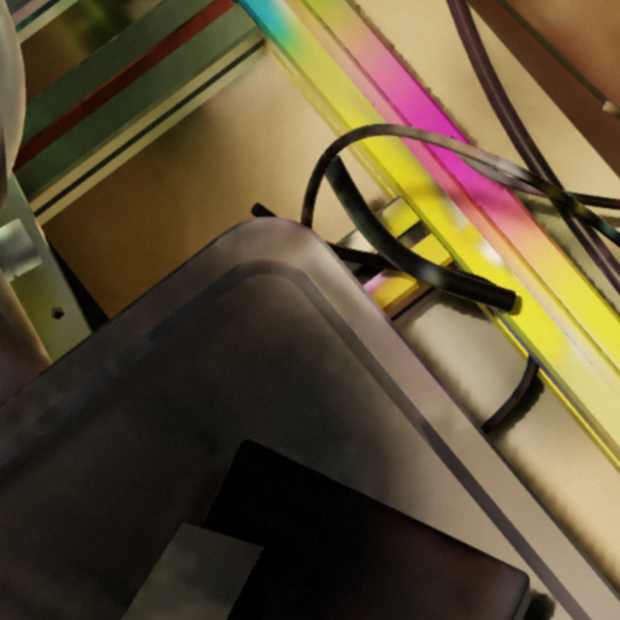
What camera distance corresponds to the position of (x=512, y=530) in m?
1.385

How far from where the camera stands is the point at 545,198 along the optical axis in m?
1.567

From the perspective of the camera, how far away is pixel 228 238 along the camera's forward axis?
142.5 centimetres

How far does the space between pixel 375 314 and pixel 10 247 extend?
7.60 inches

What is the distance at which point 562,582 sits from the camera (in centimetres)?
137.6

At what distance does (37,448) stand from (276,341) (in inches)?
4.16

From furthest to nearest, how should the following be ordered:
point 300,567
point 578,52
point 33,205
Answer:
point 578,52, point 33,205, point 300,567

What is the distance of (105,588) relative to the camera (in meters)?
1.395

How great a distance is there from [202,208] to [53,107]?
86mm

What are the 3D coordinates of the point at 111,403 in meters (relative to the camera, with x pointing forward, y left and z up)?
(1.415, 0.080, -0.038)

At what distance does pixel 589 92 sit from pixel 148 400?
109.5 centimetres

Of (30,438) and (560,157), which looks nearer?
(30,438)

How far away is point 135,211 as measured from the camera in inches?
64.57

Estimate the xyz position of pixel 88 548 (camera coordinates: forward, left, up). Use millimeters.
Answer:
(1400, 89, -95)

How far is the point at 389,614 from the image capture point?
1341 mm

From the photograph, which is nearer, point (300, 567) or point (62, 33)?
point (300, 567)

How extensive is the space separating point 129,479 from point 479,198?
263mm

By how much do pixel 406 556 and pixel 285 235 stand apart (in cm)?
15.4

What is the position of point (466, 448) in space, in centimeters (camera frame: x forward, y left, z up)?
(139.4, -6.2, -5.5)

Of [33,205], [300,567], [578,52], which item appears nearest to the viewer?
[300,567]

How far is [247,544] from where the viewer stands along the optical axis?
4.432 ft

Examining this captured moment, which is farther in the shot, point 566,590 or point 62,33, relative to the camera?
point 62,33

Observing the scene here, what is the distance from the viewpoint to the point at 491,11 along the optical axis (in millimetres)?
2479
